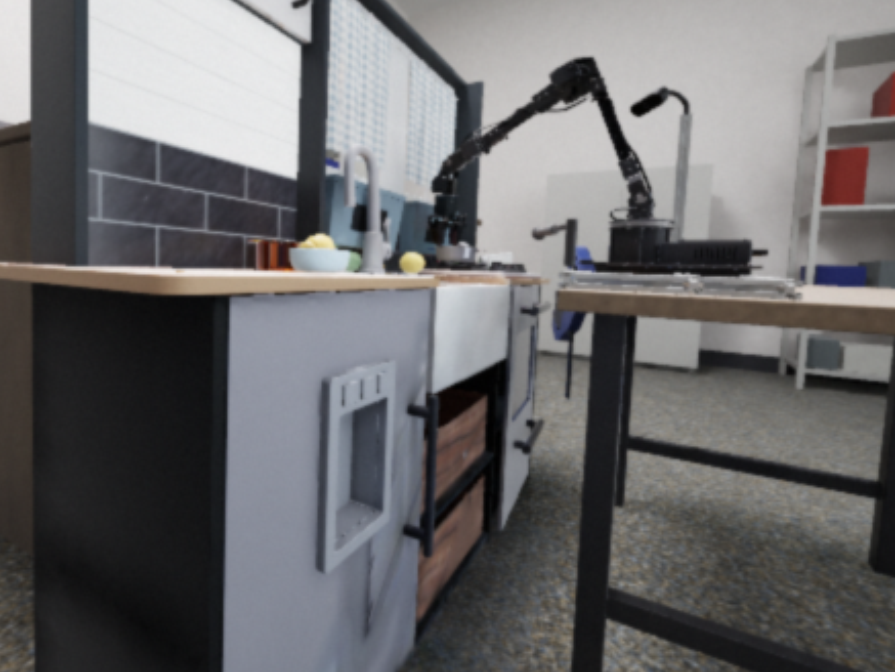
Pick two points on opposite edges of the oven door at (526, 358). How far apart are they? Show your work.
Actual size: about 48.5 cm
Edges: (519, 491), (531, 285)
Size in the image = sqrt((531 - 519)^2 + (491 - 285)^2) = 206 px
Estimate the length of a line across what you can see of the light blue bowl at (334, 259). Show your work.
Actual size: about 6.9 cm
Edges: (291, 258), (347, 262)
Size in the image = sqrt((347 - 291)^2 + (262 - 258)^2) = 56 px
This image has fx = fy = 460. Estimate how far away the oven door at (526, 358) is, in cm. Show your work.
Distance = focal length * actual size / size in the image = 460 * 48.5 / 206 = 108.3 cm
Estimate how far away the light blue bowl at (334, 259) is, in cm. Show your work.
Distance = focal length * actual size / size in the image = 460 * 6.9 / 56 = 56.7 cm
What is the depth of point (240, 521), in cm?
35.0
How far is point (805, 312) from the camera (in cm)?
43.8
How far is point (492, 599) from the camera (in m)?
0.765
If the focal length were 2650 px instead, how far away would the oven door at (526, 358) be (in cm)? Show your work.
Distance = focal length * actual size / size in the image = 2650 * 48.5 / 206 = 623.9 cm
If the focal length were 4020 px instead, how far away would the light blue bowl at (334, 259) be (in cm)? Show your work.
Distance = focal length * actual size / size in the image = 4020 * 6.9 / 56 = 495.3 cm
